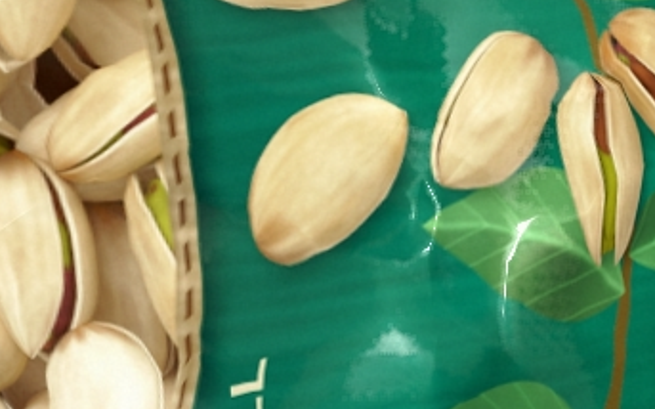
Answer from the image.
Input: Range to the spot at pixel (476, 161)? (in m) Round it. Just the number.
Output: 0.12
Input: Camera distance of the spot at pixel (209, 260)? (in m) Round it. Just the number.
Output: 0.11
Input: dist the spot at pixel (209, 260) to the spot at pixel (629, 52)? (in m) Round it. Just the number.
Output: 0.05
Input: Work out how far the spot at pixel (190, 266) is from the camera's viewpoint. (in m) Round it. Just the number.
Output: 0.11
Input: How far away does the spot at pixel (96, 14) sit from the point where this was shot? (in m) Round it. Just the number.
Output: 0.11
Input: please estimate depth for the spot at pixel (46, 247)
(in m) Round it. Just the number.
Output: 0.11
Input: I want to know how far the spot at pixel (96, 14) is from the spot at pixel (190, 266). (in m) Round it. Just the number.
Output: 0.03
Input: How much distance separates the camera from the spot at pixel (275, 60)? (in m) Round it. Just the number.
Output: 0.12
